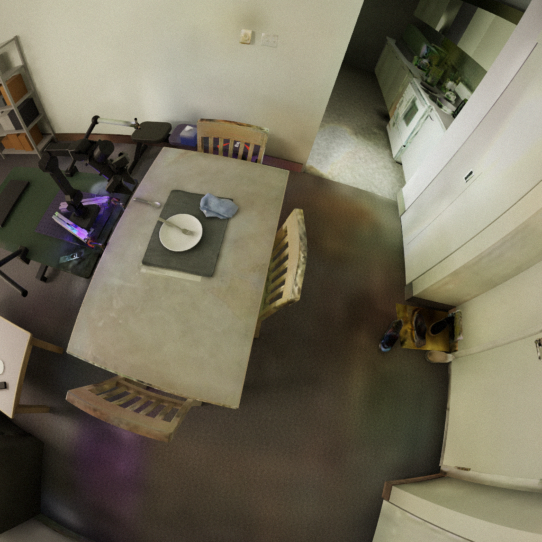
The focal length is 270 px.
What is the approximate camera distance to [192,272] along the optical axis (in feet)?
3.598

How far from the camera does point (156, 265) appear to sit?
1083 millimetres

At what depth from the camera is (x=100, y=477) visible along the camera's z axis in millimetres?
1177

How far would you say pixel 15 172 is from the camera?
1.207m

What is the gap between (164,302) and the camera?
1029mm

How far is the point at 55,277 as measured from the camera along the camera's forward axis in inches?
66.56

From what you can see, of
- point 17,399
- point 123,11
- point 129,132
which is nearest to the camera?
point 17,399

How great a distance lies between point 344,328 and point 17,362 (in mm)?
2218

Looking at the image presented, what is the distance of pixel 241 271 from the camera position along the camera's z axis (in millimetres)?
1137

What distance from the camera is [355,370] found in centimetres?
177.4

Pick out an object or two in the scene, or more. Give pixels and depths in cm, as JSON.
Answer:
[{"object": "wooden chair", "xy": [295, 219], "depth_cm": 114.4}, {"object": "blue cloth napkin", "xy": [208, 209], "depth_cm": 122.5}, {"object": "white plate", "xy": [176, 239], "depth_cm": 114.0}, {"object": "dark rectangular slab", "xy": [9, 191], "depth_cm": 111.7}, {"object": "shoe", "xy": [395, 326], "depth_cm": 188.3}]

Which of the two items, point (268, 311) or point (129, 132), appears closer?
point (268, 311)

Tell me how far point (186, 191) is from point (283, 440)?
160.6 centimetres

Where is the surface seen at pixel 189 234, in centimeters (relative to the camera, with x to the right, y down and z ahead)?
(-36.3, -16.1, 115.2)

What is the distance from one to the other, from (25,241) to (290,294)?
4.744ft

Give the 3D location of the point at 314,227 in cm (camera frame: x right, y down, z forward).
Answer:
(36.3, -36.7, 222.6)

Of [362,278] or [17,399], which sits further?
[362,278]

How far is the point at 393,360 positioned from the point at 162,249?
69.61 inches
